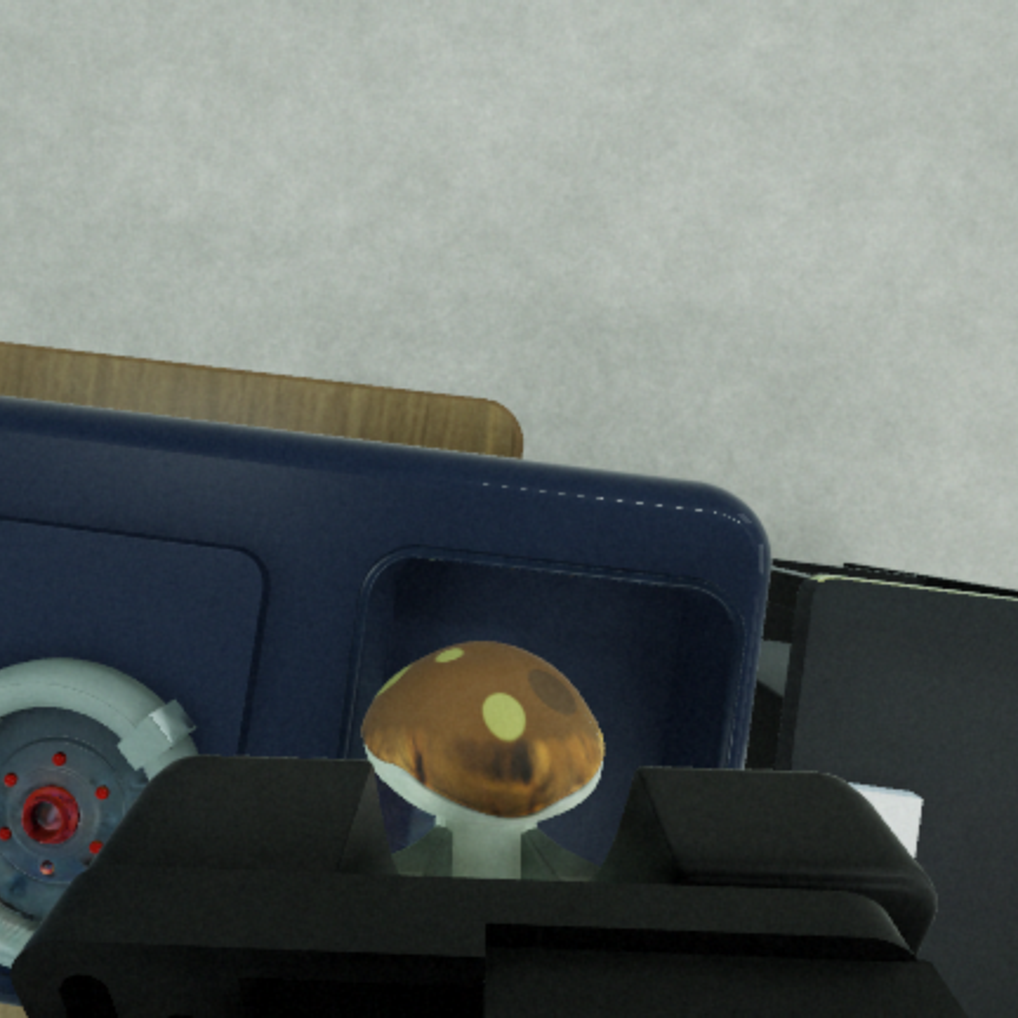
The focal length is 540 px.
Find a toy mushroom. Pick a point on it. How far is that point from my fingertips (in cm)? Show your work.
Where the fingertips would meet: at (482, 831), depth ≈ 14.6 cm
Toy mushroom: at (448, 741), depth ≈ 10.7 cm
Forward = object depth − fingertip depth = 10.7 − 14.6 = -3.9 cm
Right of the fingertips ≈ -0.8 cm
Down from the fingertips ≈ -4.1 cm
Straight-line distance = √(forward² + right² + down²) = √((-3.9)² + (-0.8)² + (-4.1)²) = 5.7 cm
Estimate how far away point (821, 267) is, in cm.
84.1
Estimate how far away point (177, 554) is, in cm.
14.4
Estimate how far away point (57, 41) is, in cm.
89.2
